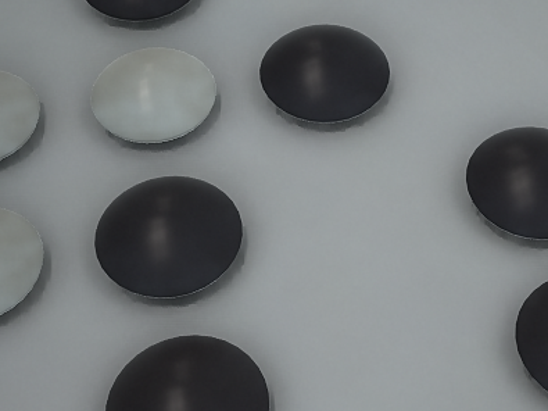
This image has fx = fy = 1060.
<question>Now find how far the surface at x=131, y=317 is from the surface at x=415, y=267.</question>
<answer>36 millimetres</answer>
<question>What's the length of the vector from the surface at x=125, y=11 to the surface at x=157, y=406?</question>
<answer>65 millimetres</answer>
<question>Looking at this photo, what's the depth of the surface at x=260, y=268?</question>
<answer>133 millimetres</answer>
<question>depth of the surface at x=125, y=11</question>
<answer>157 millimetres</answer>
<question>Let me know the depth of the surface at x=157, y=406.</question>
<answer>117 millimetres</answer>
